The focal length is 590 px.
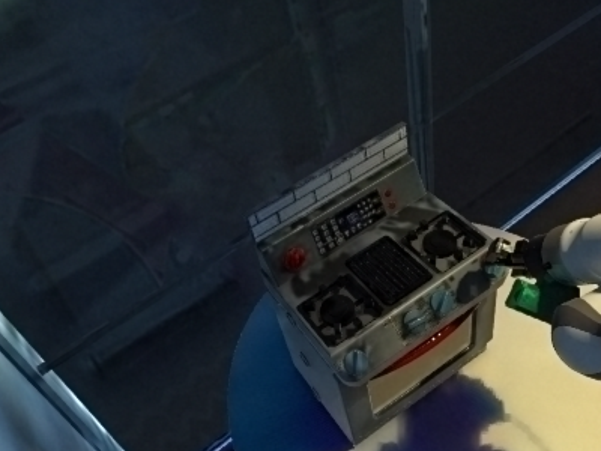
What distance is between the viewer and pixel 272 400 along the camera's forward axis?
4.372 feet

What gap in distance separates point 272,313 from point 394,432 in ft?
1.384

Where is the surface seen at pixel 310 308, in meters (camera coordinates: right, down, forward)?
(0.017, 0.145, 1.030)

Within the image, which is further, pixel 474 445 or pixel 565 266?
pixel 474 445

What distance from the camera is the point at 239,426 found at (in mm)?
1305

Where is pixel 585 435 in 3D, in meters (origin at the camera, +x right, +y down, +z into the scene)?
(0.551, 0.406, 1.171)

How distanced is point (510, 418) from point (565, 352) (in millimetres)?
551

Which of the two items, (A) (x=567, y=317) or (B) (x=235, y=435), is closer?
(A) (x=567, y=317)

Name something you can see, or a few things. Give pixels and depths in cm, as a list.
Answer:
- grey toy oven (386, 244): 109.7 cm

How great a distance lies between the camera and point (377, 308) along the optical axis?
1.009 m

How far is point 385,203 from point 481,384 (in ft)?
1.515

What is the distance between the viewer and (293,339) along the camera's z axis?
1.193 meters

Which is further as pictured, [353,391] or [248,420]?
[248,420]

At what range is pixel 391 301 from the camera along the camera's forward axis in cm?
101.0

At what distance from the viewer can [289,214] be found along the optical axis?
1.057 m

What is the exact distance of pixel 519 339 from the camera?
1.331m

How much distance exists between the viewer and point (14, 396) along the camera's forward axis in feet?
4.179

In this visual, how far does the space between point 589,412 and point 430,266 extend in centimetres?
47.9
